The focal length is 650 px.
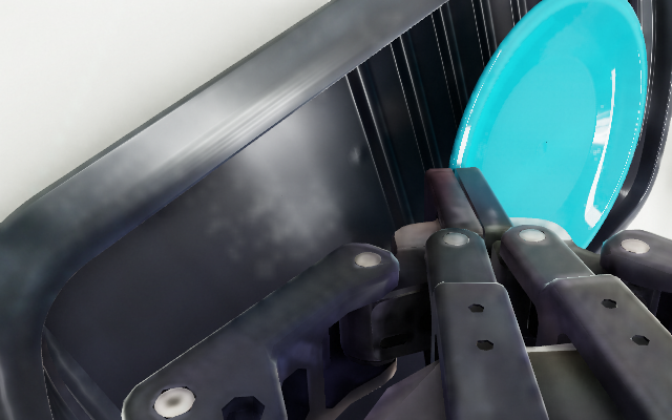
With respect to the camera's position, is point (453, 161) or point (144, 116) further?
point (453, 161)

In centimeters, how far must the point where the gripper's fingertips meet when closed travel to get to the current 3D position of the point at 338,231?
3.7

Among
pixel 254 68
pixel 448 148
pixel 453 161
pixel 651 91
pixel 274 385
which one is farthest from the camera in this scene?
pixel 651 91

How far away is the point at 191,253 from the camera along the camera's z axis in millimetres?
163

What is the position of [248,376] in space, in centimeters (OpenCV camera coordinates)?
(-1.3, 2.4, 9.5)

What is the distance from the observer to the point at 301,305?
111mm

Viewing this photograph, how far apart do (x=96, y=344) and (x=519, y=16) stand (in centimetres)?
16.4

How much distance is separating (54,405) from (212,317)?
53 mm

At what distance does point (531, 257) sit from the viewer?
0.398 feet

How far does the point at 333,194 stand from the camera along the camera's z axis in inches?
7.40

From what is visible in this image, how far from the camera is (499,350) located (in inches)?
3.61

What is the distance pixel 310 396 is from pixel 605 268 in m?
0.061

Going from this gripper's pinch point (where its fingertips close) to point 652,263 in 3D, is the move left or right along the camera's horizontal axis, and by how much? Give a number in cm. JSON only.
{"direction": "right", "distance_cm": 2.7}

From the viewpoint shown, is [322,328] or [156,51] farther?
[156,51]

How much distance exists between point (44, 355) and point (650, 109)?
8.95 inches

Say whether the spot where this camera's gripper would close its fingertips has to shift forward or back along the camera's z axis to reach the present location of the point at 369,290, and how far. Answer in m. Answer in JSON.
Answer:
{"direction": "back", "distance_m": 0.058}

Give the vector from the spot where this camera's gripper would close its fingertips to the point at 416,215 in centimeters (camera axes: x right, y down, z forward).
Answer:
(-0.4, 0.5, 4.1)

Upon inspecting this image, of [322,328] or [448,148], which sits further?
[448,148]

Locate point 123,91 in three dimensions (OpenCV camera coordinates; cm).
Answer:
(-4.6, -2.6, 14.1)

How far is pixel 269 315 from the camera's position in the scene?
4.26 inches

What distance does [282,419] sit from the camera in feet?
0.289

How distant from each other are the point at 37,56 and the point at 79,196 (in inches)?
1.41

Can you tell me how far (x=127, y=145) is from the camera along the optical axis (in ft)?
0.378

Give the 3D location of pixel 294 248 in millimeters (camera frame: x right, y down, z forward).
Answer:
(-12, 11, 185)

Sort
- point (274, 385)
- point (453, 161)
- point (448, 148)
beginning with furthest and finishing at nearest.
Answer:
point (448, 148), point (453, 161), point (274, 385)

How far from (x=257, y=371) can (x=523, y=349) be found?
0.038 m

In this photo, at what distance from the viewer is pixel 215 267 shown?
169 mm
